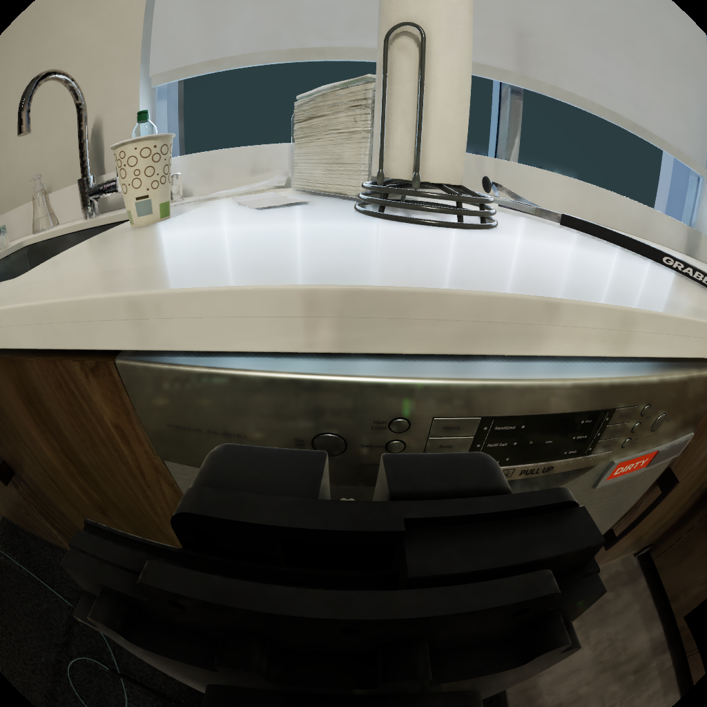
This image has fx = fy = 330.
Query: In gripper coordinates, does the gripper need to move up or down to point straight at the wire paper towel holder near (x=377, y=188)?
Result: Up.
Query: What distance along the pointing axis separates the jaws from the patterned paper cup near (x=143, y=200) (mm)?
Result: ~254 mm.
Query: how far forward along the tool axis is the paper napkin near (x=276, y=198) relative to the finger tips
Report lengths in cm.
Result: ~39.9 cm.
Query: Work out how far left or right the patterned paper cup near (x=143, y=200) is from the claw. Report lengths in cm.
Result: Left by 25.5 cm.
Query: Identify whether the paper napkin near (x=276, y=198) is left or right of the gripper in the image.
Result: Left.
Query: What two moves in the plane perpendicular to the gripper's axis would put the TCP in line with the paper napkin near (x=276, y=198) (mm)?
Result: Left by 116 mm / up by 167 mm.
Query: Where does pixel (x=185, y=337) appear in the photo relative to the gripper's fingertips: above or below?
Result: Above.
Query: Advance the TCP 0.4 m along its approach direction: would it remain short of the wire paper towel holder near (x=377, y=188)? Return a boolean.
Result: False
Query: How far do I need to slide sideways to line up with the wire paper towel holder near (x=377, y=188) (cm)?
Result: Right by 2.6 cm.
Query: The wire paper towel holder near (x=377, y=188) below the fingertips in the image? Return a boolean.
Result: False.
